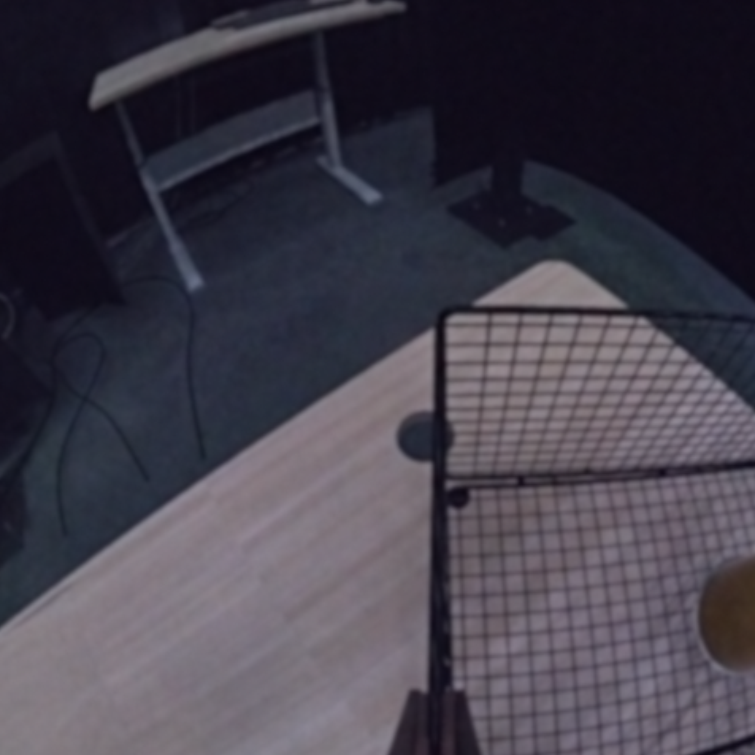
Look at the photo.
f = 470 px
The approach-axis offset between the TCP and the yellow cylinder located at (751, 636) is 7.2 centimeters.
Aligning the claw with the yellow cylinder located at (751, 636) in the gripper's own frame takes 16.9 centimeters to the right and 2.1 centimeters down.
